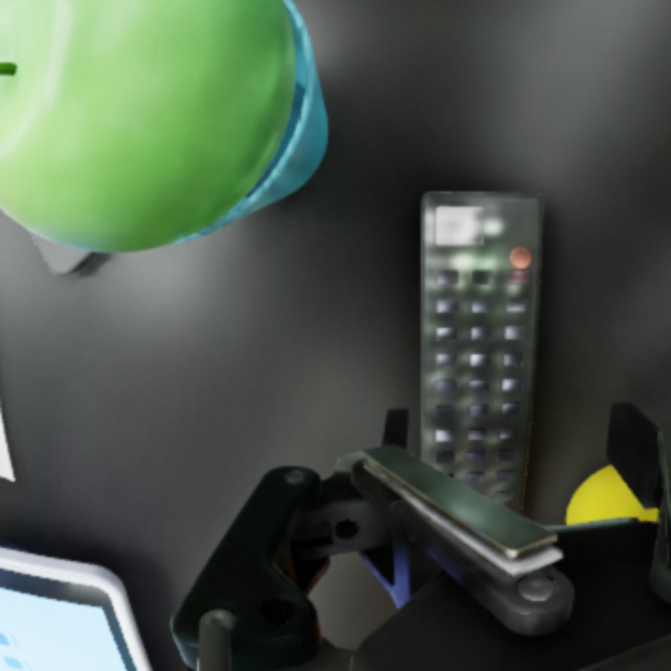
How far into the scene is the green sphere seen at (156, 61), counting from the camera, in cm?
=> 6.7 cm.
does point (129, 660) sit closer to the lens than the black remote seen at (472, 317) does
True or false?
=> False.
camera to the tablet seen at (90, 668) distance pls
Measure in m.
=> 0.246 m.
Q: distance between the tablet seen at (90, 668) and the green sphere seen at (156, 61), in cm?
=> Roughly 34.0 cm.
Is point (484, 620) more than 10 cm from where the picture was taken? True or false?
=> False.
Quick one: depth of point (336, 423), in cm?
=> Roughly 21.9 cm from the viewpoint.
